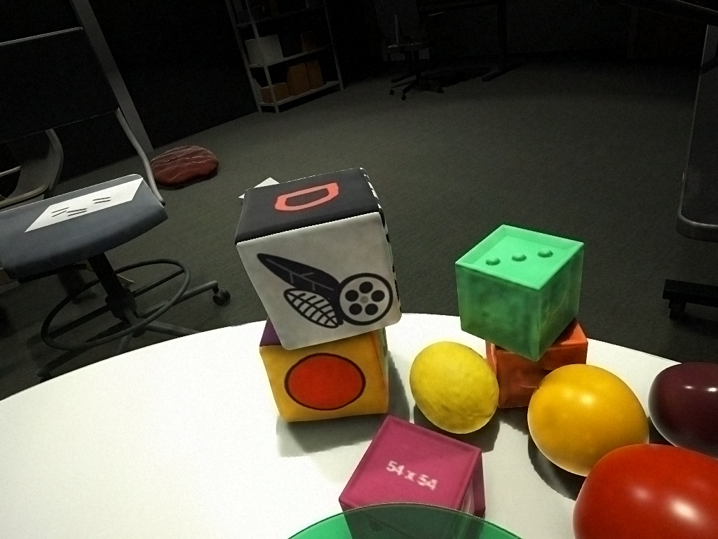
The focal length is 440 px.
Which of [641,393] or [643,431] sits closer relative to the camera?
[643,431]

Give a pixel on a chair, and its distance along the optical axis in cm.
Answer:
[64, 92], 144.8 cm

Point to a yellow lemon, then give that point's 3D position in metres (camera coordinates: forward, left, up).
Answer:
(447, 372), at (0.269, -0.054, -0.062)

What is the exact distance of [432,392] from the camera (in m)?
0.271

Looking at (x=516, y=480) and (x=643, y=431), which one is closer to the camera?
(x=643, y=431)

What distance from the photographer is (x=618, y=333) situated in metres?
1.325

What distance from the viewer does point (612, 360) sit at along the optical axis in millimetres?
318

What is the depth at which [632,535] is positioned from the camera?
166 mm

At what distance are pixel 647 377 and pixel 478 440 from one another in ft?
0.408

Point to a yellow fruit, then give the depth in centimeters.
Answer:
(560,408), 23.6 centimeters

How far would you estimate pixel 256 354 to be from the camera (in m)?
0.401

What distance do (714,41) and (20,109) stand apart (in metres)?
1.831

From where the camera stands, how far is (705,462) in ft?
0.579

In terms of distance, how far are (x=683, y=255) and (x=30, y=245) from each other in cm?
209.3

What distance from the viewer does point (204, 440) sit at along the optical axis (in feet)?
1.077

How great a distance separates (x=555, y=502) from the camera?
0.798 feet

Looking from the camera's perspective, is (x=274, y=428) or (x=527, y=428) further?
(x=274, y=428)

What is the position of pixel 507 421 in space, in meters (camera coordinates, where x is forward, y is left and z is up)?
(0.292, -0.098, -0.100)

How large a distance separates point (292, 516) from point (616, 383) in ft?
0.655

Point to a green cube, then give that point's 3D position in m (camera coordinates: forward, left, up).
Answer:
(522, 314), at (0.252, -0.093, -0.026)

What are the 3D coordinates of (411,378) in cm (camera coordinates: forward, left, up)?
(29.0, -3.4, -7.1)
